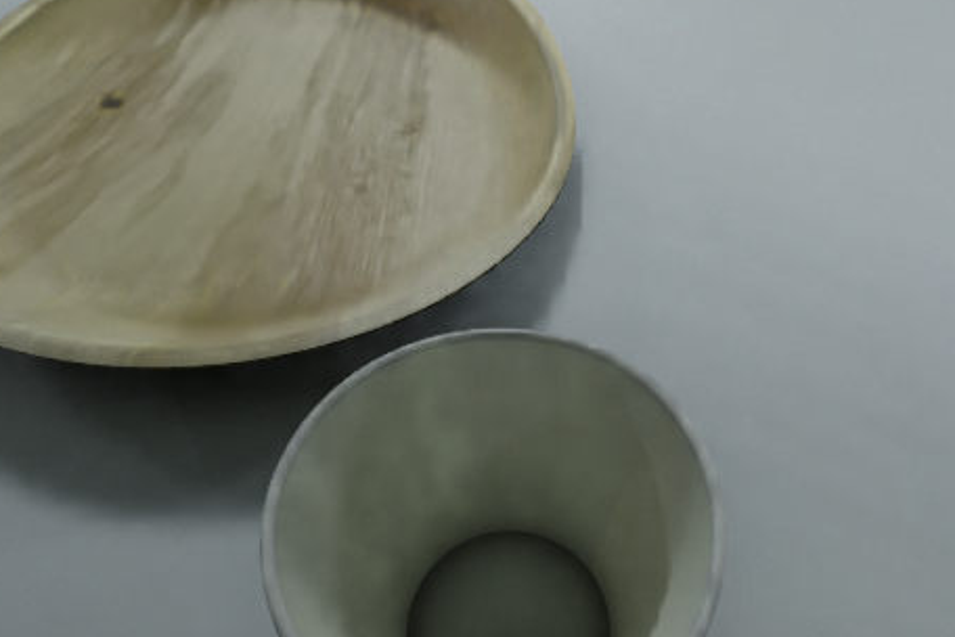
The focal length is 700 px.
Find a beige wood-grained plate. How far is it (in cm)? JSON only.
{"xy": [135, 103], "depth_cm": 30.1}
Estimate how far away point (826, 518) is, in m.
0.215
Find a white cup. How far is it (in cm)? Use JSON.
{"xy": [480, 470], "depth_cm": 17.6}
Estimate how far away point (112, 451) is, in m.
0.223
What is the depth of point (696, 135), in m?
0.299
